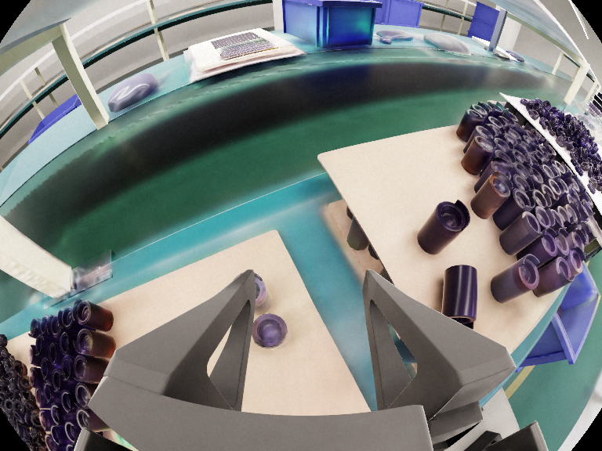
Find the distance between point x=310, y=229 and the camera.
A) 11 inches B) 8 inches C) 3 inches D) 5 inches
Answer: A
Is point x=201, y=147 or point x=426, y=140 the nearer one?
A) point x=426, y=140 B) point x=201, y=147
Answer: A
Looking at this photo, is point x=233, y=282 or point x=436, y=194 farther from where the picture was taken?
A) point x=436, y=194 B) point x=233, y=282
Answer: A
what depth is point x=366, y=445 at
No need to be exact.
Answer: 1 inch.
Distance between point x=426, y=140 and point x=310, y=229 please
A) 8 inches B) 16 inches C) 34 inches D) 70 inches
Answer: A
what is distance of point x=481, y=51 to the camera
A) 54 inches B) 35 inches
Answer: B
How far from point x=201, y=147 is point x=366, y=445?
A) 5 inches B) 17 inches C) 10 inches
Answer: B
